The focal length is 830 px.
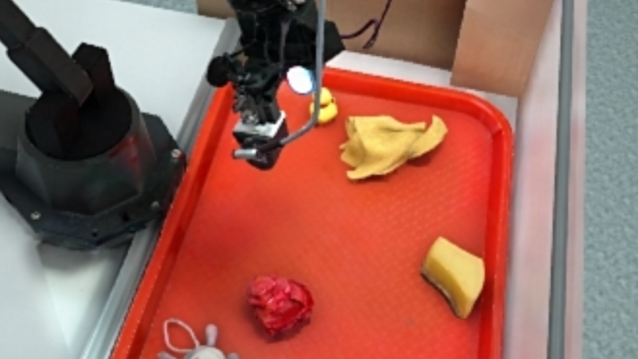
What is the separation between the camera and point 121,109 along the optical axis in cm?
71.9

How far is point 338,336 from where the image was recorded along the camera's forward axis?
698mm

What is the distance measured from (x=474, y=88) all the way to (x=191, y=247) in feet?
1.134

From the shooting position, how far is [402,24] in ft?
2.840

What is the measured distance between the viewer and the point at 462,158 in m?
0.815

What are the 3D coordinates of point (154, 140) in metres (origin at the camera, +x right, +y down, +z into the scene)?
(-0.153, -0.037, 0.784)

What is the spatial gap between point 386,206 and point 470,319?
13.2 centimetres

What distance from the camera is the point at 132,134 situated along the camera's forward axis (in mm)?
709

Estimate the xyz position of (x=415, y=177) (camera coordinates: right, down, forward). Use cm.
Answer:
(9.4, -0.2, 79.9)

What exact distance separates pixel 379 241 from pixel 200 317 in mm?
171

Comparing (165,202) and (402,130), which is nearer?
(165,202)

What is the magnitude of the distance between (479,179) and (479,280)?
0.130 metres

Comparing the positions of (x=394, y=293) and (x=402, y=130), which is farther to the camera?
(x=402, y=130)

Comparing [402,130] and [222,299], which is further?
[402,130]

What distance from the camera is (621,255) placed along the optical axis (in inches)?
64.50

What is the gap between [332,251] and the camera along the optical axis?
0.747 meters

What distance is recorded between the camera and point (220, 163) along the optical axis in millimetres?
801
